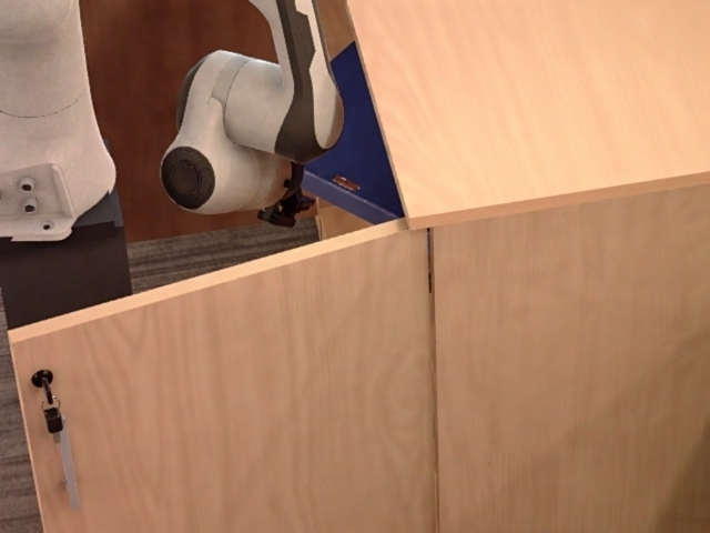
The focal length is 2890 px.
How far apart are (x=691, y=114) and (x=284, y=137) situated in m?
0.45

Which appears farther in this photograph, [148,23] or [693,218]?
[148,23]

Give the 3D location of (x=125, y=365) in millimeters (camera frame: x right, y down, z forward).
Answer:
(-234, 102, 2954)

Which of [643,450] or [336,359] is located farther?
[643,450]

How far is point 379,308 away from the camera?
3.03m

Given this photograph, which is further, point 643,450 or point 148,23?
point 148,23

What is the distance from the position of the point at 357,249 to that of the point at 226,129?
0.30 meters

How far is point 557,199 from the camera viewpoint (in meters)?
2.97

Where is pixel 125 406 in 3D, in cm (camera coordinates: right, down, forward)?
(-23.8, 14.6, 299.6)

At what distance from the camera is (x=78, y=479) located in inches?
119.88

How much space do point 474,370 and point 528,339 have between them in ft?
0.23

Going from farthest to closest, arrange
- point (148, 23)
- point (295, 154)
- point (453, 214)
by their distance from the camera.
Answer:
point (148, 23)
point (295, 154)
point (453, 214)

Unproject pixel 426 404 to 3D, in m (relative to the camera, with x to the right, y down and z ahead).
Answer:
(0.078, 0.151, 3.164)

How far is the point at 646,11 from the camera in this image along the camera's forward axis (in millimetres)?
3160

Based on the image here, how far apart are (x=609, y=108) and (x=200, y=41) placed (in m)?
0.96

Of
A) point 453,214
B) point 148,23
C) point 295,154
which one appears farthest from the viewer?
point 148,23

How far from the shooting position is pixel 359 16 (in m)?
3.17

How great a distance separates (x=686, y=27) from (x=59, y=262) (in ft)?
2.38

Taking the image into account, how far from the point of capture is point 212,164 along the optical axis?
3.15 metres

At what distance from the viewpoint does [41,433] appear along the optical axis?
2978 mm

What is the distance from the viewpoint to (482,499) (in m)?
3.29

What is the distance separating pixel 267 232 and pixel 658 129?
4.159 feet

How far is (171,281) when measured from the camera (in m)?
4.15
